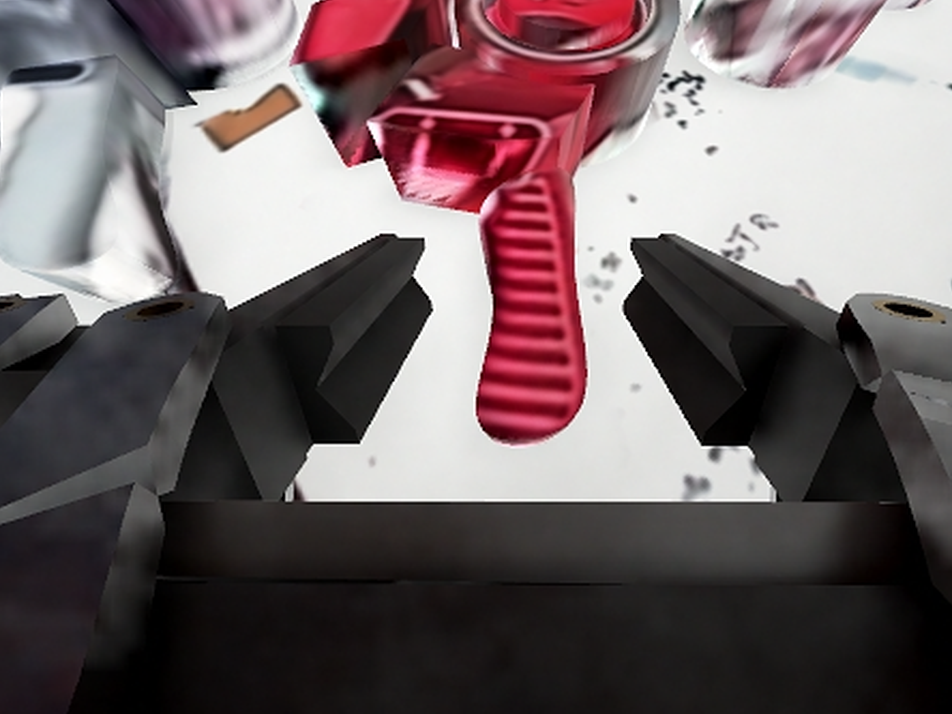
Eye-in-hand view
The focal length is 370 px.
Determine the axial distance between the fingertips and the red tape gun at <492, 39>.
That'd be 87 mm.
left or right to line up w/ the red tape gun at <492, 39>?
My answer: left.
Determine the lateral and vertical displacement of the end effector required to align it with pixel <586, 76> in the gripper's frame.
Go 24 mm to the right and 58 mm up.
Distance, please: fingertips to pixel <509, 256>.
Around 31 mm, I'd say.
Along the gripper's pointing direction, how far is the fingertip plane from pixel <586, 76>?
Roughly 72 mm.
